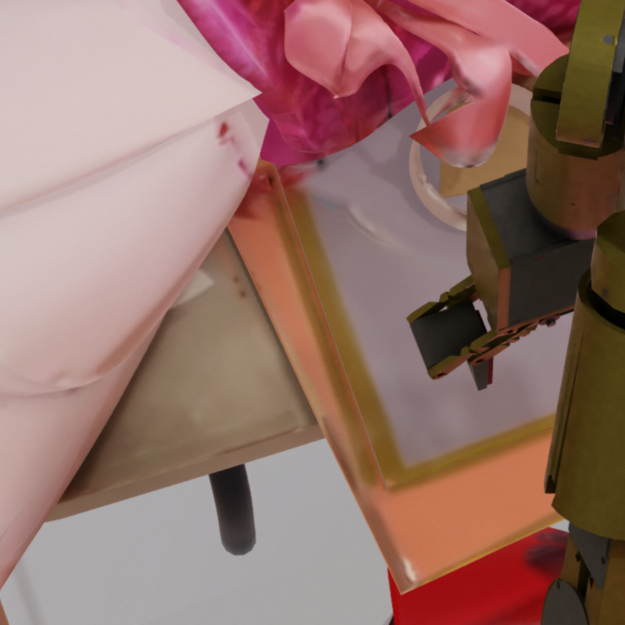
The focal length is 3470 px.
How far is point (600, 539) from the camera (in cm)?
150.0
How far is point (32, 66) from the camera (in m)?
1.802
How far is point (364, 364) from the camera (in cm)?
186.4
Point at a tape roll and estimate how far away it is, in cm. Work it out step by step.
Location: (428, 191)
Edge pixels: (409, 156), (460, 229)
Span in the image = sqrt((460 - 409)^2 + (229 - 156)^2) = 89 px
True span: about 4.9 cm
Distance from the camera = focal length * true span / span in the image = 3470 * 4.9 / 89 = 191.0 cm
